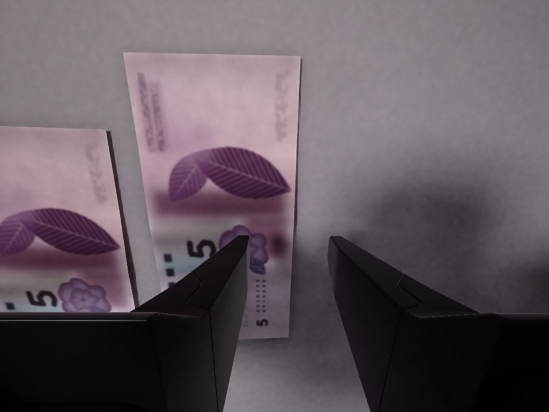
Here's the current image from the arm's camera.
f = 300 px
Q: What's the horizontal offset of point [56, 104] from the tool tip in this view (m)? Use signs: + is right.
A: -0.087
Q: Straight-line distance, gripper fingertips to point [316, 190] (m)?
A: 0.032
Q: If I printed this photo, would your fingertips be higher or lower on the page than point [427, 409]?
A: higher
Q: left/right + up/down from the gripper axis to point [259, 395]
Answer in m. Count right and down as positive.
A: (-0.014, 0.116)
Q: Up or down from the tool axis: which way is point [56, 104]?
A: up
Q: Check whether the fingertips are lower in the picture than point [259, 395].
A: no
